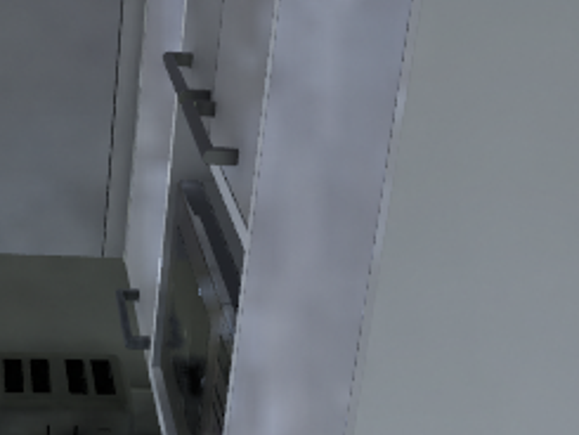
distance between pixel (176, 69) and the toaster at (72, 398) - 1.03 m.
viewer distance to the toaster at (72, 398) - 2.59 m.
deeper of pixel (176, 69) and pixel (270, 275) - Pixel (176, 69).
pixel (249, 213) depth value - 1.38 m.
pixel (258, 410) to pixel (10, 239) straight line - 1.18 m.
pixel (10, 239) depth from viewpoint - 2.39 m.
pixel (237, 121) depth value - 1.46 m.
